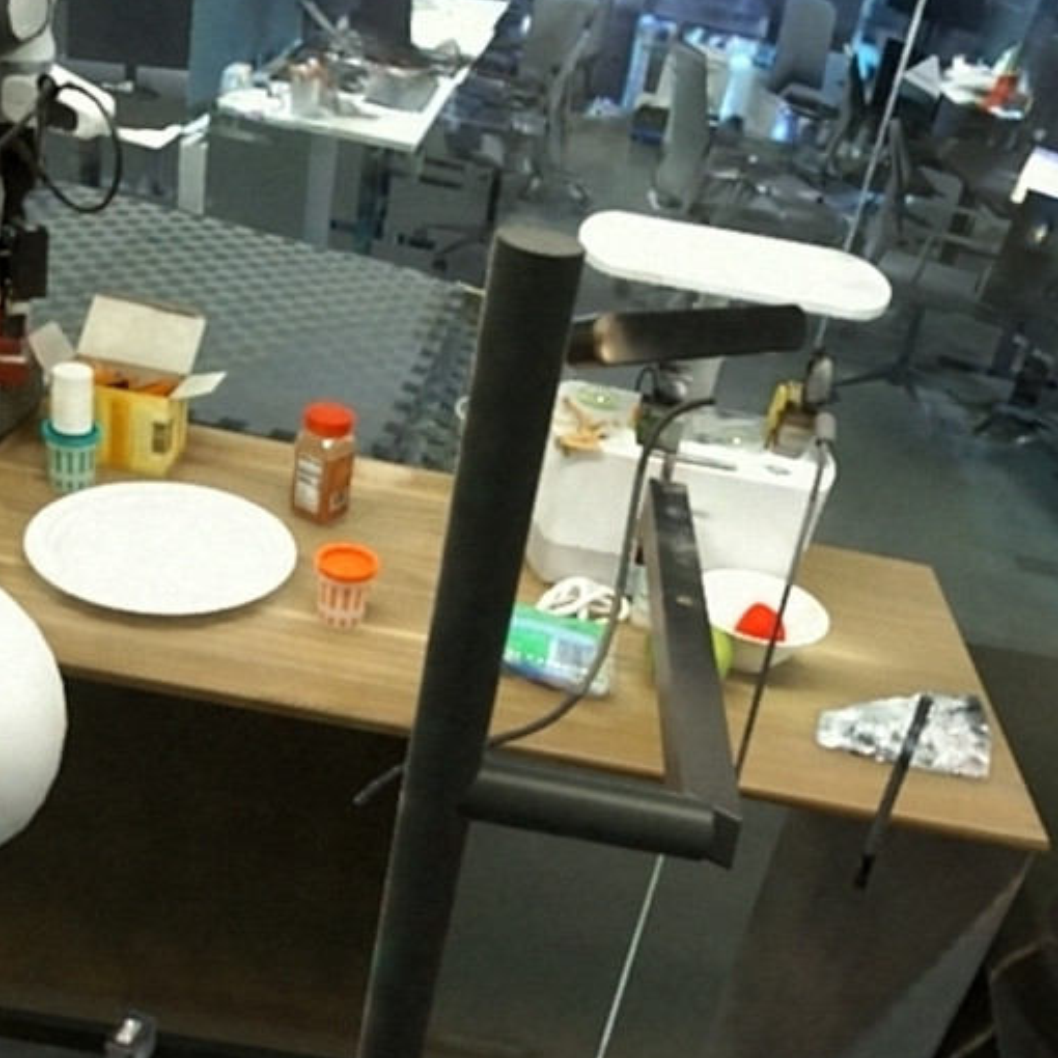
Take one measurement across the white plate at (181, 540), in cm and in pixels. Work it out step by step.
Physical span: about 21.7 cm
Edge pixels: (24, 547), (294, 547)
Span in the image = 294 - 24 = 270 px
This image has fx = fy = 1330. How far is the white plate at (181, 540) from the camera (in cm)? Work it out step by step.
Distance from the camera = focal length * physical span / span in the image = 1330 * 21.7 / 270 = 106.9 cm
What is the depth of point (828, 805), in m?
1.024
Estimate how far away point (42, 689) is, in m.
0.456
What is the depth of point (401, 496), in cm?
132.7
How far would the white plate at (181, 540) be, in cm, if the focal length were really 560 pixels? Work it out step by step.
Distance from the camera = focal length * physical span / span in the image = 560 * 21.7 / 270 = 45.0 cm
